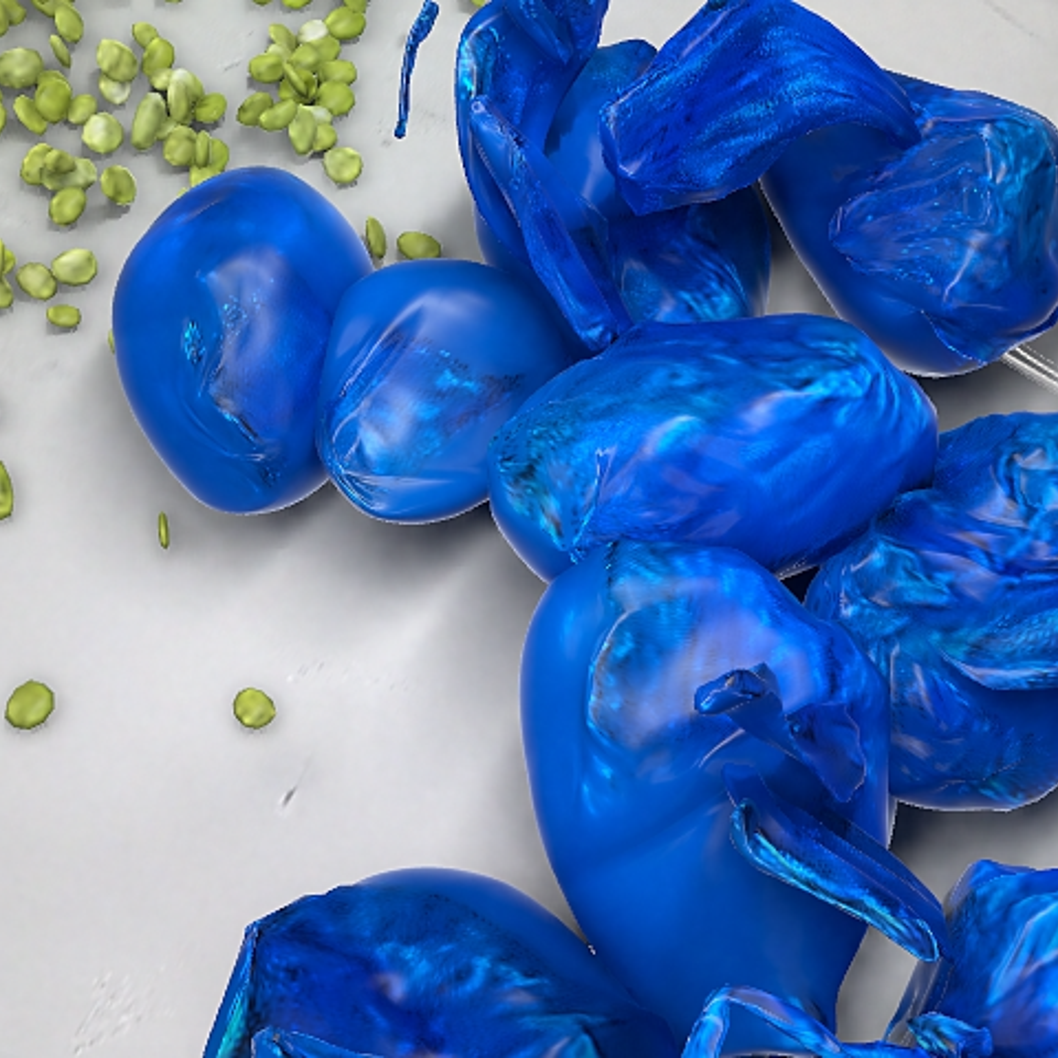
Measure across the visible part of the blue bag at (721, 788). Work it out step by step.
Physical size ≈ 13.4 cm
Endpoints: (538, 832), (890, 748)
Apparent size = √((890 - 538)² + (832 - 748)²) = 362 px
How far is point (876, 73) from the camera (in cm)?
74.8
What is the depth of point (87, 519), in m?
0.811
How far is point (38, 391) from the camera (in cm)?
84.2
